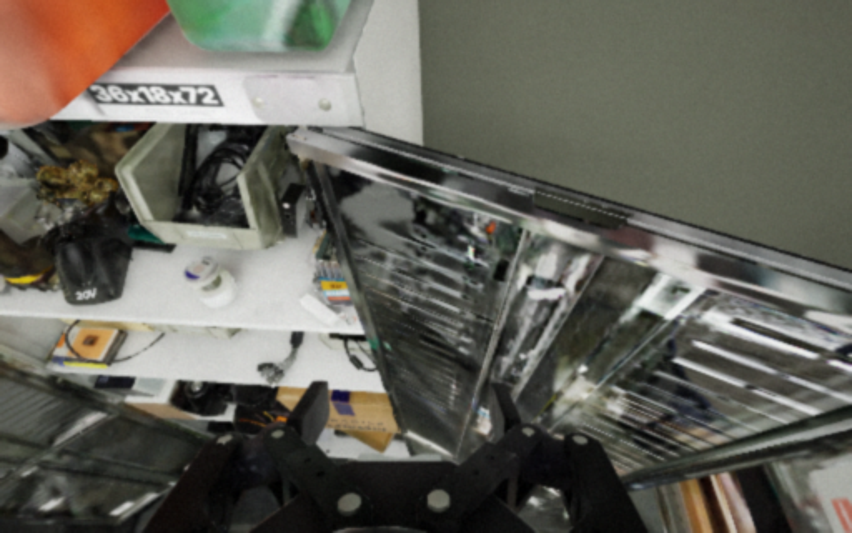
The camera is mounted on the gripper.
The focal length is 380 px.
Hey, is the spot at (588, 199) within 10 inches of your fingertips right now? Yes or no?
yes
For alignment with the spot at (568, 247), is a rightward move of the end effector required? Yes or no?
yes
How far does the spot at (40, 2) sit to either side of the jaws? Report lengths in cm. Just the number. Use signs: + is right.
-17.7
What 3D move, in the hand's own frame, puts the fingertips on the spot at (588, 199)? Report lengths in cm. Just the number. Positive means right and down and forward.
[10.0, -10.1, 2.0]
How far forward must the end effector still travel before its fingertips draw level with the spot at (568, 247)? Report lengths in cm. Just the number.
2.5
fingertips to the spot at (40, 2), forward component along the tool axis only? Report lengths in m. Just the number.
0.008
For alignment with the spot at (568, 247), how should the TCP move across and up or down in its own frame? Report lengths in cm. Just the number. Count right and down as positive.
[9.2, -7.4]
